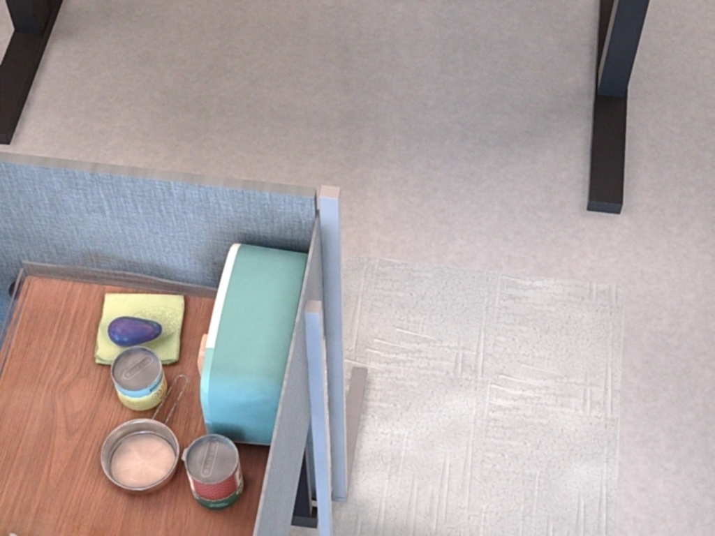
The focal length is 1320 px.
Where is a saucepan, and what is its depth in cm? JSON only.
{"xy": [133, 445], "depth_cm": 169.0}
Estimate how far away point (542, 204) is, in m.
2.741
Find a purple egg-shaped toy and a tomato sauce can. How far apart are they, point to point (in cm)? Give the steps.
Purple egg-shaped toy: pixel (131, 326), depth: about 173.4 cm
Tomato sauce can: pixel (207, 460), depth: about 159.9 cm
Offset in the image plane: about 19.4 cm
Depth offset = 173.4 - 159.9 = 13.5 cm
Total distance = sqrt(offset in the image plane^2 + depth offset^2) = sqrt(19.4^2 + 13.5^2) = 23.6 cm
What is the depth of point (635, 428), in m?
2.456
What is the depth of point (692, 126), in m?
2.854
